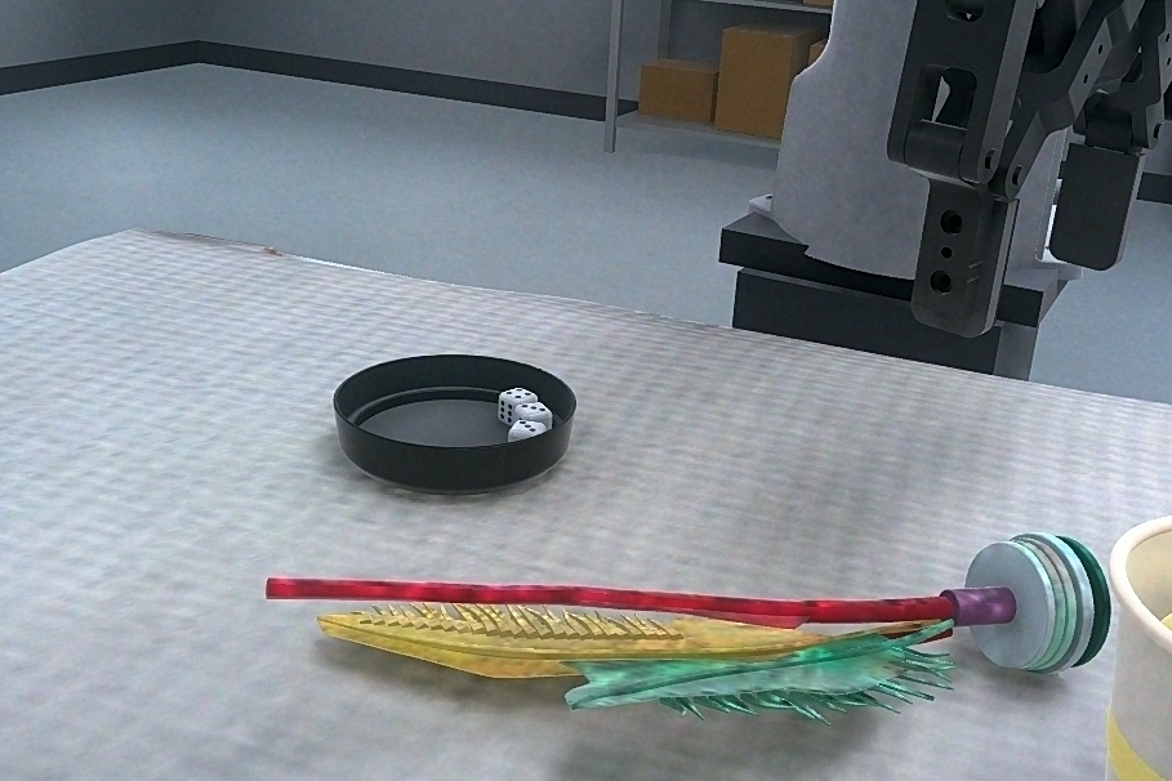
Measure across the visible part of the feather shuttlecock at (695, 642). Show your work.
Real size ≈ 17.4 cm
Edge pixels: (421, 659), (1110, 618)
Apparent size = √((1110 − 421)² + (659 − 618)²) = 690 px
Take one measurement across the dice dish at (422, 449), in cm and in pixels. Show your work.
Real size ≈ 7.7 cm
Edge pixels: (336, 425), (572, 425)
Apparent size = 572 − 336 = 236 px
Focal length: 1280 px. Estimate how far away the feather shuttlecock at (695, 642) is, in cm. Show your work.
Distance = focal length × real size / apparent size = 1280 × 17.4 / 690 = 32.3 cm
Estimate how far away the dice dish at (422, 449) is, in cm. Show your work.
Distance = focal length × real size / apparent size = 1280 × 7.7 / 236 = 41.8 cm
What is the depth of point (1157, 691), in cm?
23.1
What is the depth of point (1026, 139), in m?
0.314
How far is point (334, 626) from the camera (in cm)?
32.4
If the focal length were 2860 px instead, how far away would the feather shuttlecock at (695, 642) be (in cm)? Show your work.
Distance = focal length × real size / apparent size = 2860 × 17.4 / 690 = 72.1 cm
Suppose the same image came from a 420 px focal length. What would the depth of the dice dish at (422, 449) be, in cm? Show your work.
Distance = focal length × real size / apparent size = 420 × 7.7 / 236 = 13.7 cm
